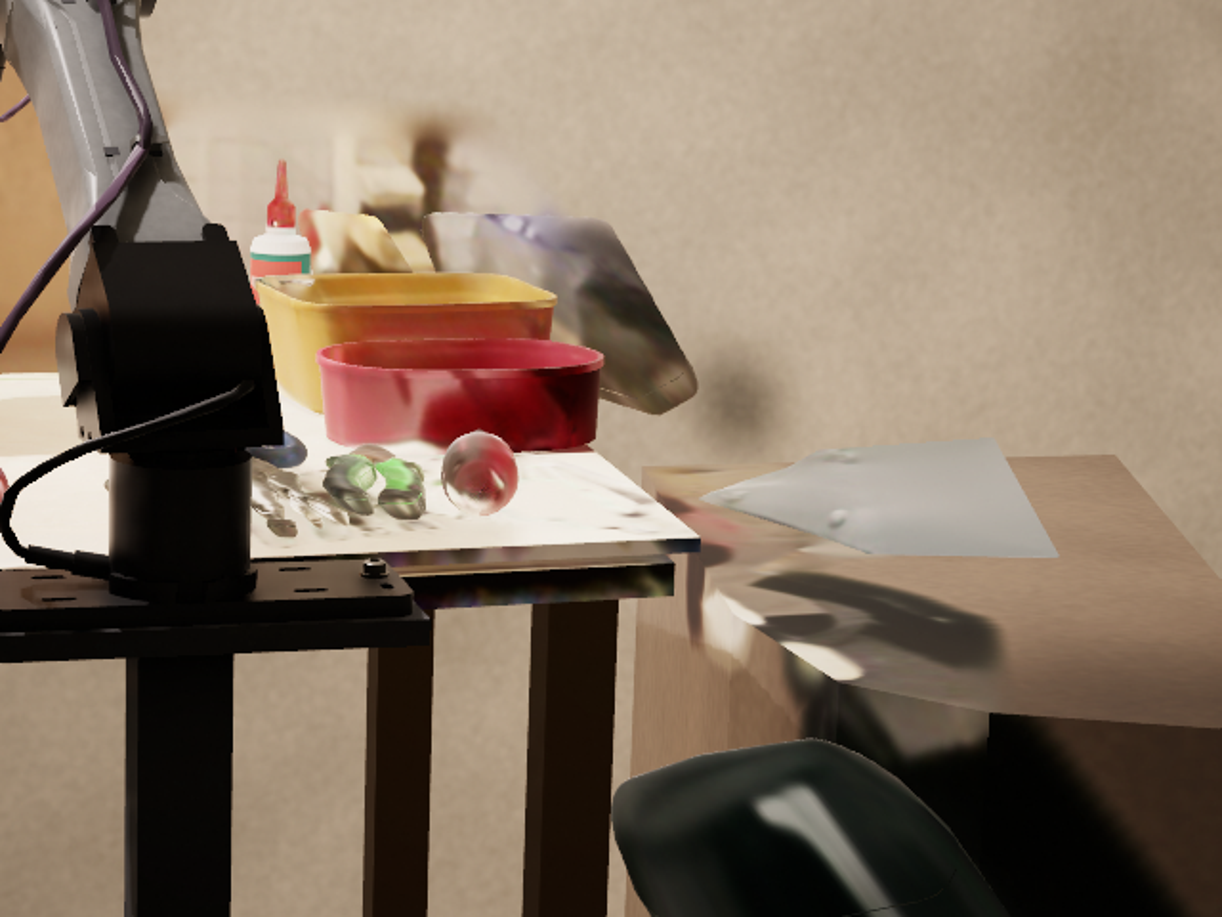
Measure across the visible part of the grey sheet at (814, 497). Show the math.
Actual size ≈ 20.0 cm
Opposite edges: (701, 497), (1026, 497)
Size in the image = 1026 - 701 = 325 px
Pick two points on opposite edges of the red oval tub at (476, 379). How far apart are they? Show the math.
Actual size ≈ 17.0 cm
Opposite edges: (323, 396), (599, 396)
Size in the image = 599 - 323 = 276 px
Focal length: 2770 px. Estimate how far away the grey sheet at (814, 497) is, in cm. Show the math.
Distance from the camera = focal length × actual size / size in the image = 2770 × 20.0 / 325 = 170.5 cm
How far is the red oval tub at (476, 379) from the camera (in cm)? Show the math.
Distance from the camera = focal length × actual size / size in the image = 2770 × 17.0 / 276 = 170.6 cm
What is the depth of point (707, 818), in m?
1.42
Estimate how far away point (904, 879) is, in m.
1.43
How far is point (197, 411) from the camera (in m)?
1.18
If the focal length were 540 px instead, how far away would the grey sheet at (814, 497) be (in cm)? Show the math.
Distance from the camera = focal length × actual size / size in the image = 540 × 20.0 / 325 = 33.2 cm
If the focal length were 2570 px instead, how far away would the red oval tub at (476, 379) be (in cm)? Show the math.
Distance from the camera = focal length × actual size / size in the image = 2570 × 17.0 / 276 = 158.3 cm
